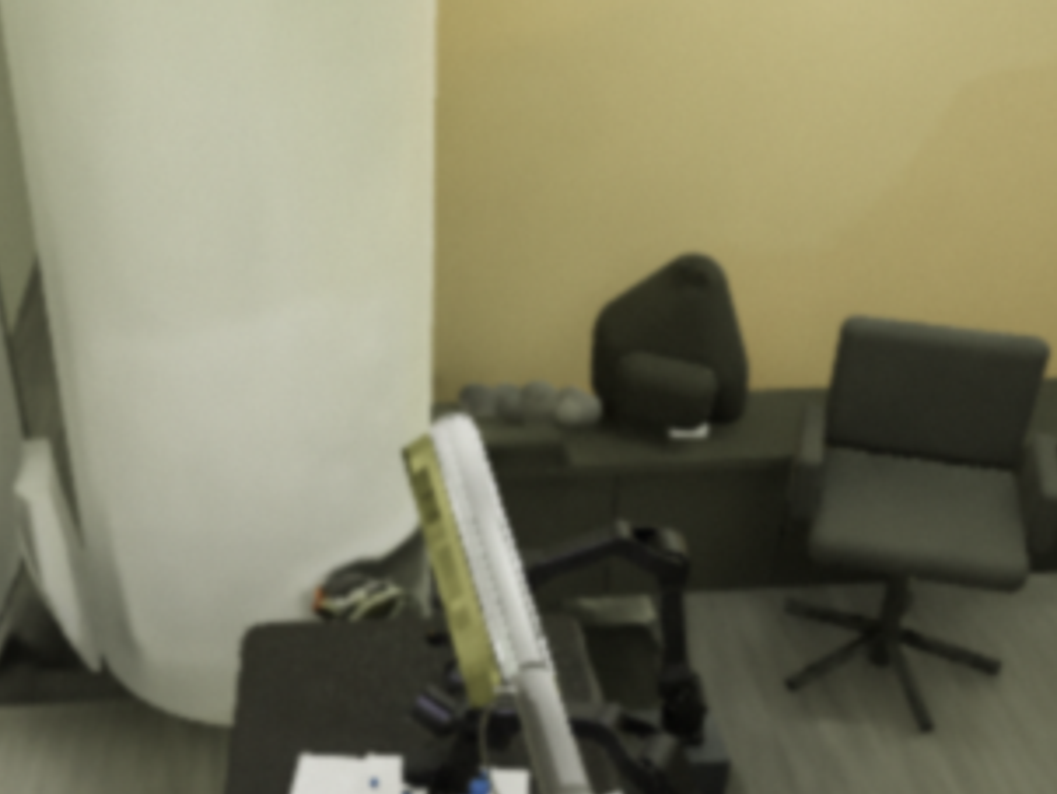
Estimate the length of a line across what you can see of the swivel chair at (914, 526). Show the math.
Physical size ≈ 61.1 cm
Opposite edges: (788, 511), (1049, 543)
Apparent size = √((1049 − 788)² + (543 − 511)²) = 263 px
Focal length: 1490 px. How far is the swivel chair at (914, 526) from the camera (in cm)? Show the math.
Distance = focal length × physical size / apparent size = 1490 × 61.1 / 263 = 346.2 cm
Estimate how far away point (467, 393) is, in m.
3.954
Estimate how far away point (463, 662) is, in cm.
165.0
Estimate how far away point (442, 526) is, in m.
1.735
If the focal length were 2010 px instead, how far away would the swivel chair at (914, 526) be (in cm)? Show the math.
Distance = focal length × physical size / apparent size = 2010 × 61.1 / 263 = 467.0 cm
